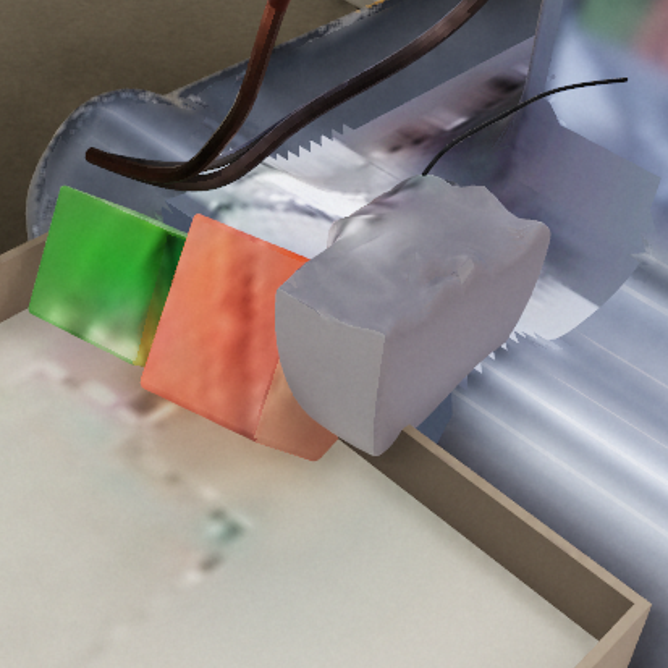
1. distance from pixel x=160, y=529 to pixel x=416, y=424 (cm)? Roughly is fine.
~11cm
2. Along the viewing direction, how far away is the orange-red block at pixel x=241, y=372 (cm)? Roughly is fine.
I'd estimate 48cm.
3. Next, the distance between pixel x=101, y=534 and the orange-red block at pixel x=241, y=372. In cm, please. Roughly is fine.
I'd say 8cm.
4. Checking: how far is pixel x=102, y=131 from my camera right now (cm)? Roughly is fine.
Maybe 62cm.
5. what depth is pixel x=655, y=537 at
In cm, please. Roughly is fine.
The camera is 46cm from pixel x=655, y=537.
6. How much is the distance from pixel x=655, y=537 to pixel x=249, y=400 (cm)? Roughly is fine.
About 16cm, straight-line.
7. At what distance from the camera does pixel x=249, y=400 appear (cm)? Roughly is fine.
Close to 48cm.
